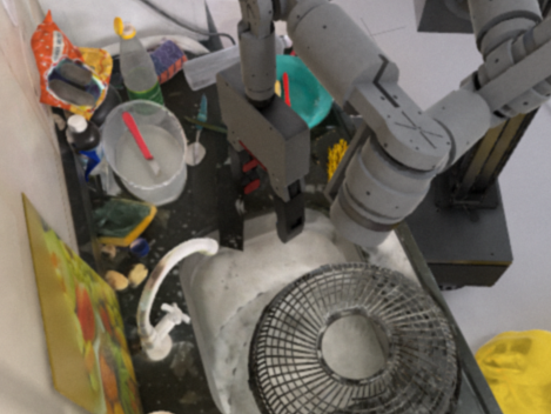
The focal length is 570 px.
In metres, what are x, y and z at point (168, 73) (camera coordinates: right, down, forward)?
(-0.227, -0.284, 1.225)

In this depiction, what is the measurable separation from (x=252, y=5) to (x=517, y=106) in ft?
1.24

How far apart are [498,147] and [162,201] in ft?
3.02

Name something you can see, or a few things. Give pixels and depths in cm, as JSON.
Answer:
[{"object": "clear plastic tub", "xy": [167, 131], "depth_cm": 117.2}, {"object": "white tap", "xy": [148, 348], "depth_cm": 93.4}, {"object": "fruit print board", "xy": [67, 300], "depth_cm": 74.7}, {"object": "orange printed bag", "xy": [58, 67], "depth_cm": 104.4}, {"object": "black fan grille", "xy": [445, 365], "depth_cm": 86.6}]

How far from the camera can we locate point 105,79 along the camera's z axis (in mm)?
1088

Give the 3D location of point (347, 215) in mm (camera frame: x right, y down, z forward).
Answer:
(78, 10, 615)

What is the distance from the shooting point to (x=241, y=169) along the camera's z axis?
3.307 feet

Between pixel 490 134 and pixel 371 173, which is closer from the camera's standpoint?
pixel 371 173

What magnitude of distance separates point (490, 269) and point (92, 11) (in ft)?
4.11

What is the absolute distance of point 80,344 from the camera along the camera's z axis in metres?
0.74

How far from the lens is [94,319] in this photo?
2.741 ft

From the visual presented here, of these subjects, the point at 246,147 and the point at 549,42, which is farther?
the point at 246,147

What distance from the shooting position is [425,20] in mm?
1008

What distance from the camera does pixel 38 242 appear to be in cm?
70.2

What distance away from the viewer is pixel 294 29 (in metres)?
0.65

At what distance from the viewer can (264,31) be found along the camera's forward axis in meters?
0.70

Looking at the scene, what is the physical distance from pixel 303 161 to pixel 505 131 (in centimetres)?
82.2

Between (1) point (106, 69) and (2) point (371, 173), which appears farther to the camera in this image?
(1) point (106, 69)
